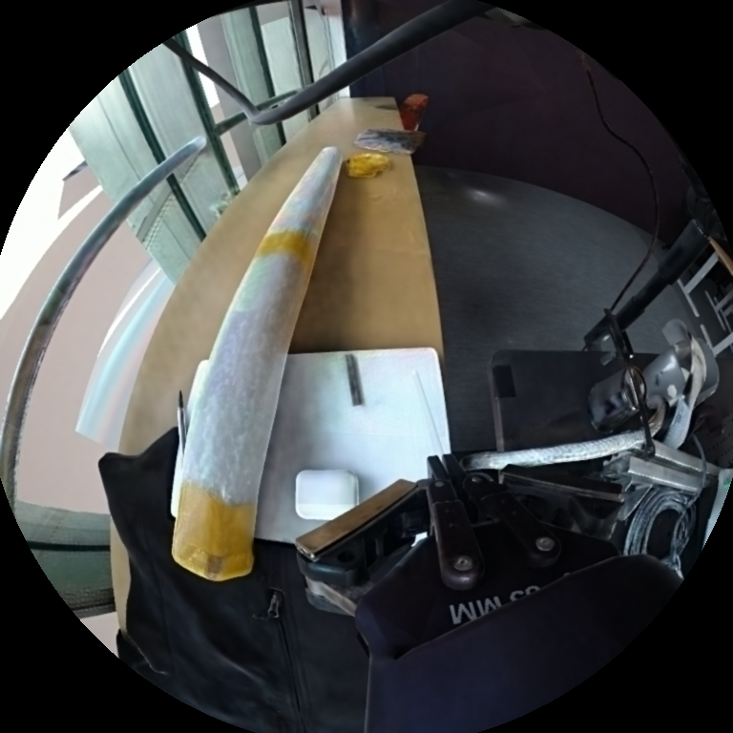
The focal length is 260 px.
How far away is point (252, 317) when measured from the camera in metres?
0.237

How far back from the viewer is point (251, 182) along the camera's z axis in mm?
561

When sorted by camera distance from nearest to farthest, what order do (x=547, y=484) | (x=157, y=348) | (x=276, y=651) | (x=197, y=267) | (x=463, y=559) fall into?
(x=463, y=559) < (x=547, y=484) < (x=276, y=651) < (x=157, y=348) < (x=197, y=267)

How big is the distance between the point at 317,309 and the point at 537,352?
273 millimetres

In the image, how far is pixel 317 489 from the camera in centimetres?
20.0

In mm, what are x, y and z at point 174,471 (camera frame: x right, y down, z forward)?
(-222, 121, 231)

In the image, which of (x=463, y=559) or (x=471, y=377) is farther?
(x=471, y=377)

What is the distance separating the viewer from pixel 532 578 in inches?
1.75

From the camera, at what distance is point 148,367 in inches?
12.44

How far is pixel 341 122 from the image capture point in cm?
84.2

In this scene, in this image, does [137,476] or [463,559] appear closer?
[463,559]

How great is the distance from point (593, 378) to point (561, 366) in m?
0.050

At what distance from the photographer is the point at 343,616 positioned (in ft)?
0.533

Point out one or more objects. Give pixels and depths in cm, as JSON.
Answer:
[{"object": "white earbud case", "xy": [336, 501], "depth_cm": 19.4}, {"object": "long wrapped package", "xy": [216, 492], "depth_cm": 16.6}, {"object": "grey plastic bag", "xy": [398, 144], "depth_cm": 59.5}, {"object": "translucent strip", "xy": [429, 423], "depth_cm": 18.2}]

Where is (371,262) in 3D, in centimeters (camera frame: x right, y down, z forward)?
(0.8, -15.3, 37.0)

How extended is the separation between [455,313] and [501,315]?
24.1cm

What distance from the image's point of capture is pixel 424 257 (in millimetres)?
372

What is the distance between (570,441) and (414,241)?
0.357 m
